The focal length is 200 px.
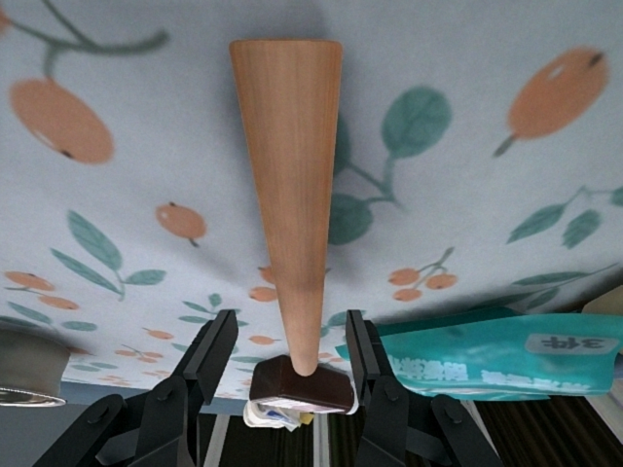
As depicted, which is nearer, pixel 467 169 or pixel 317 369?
pixel 467 169

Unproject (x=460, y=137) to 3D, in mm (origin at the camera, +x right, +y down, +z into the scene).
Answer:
(54, -35, 71)

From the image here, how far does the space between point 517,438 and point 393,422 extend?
87.5 cm

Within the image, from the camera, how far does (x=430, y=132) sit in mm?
70

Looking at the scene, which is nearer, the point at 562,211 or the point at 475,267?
the point at 562,211

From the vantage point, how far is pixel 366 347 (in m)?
0.089

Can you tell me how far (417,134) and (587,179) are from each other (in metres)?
0.077

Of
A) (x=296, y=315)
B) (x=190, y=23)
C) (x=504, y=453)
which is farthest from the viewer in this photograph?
(x=504, y=453)

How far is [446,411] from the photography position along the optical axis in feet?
0.213

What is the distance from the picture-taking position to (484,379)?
0.435ft

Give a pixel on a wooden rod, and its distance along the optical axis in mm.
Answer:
(303, 81), 40 mm

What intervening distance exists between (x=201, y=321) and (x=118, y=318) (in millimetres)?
72

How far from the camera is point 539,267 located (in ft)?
0.391

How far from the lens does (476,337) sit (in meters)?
0.130

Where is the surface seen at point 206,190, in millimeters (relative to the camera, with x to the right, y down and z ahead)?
(-46, -19, 86)

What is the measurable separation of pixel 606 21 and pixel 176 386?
6.79 inches

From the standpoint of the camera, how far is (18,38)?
5.5cm

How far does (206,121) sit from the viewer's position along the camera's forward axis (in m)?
0.068
